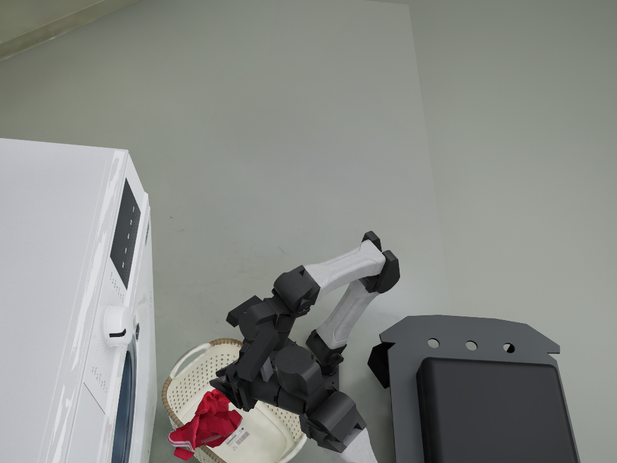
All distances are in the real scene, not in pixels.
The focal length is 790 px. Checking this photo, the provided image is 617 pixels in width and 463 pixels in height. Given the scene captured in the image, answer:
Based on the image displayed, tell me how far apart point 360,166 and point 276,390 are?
4.269 ft

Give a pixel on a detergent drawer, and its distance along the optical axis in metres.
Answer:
(83,441), 0.959 metres

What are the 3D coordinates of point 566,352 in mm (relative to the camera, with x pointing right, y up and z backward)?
(693, -325, -2112)

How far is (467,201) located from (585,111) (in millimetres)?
688

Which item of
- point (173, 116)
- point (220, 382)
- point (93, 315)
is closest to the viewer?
point (93, 315)

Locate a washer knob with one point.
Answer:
(114, 322)

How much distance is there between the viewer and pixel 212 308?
6.776ft

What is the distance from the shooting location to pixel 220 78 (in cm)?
265.6

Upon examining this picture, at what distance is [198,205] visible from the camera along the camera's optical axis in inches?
90.04

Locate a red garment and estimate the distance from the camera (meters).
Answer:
[217,426], 1.425 meters

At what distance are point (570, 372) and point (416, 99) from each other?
109.3 cm

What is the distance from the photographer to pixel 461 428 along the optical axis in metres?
1.61

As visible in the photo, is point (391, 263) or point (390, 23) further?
point (390, 23)

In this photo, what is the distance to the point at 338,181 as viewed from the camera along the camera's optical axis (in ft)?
7.93

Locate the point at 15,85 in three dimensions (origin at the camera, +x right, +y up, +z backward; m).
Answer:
(-0.939, 0.468, -2.515)

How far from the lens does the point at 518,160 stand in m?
2.58

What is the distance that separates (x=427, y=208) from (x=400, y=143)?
11.14 inches

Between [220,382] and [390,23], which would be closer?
[220,382]

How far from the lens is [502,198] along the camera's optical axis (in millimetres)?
2455

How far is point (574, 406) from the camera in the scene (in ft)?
6.59
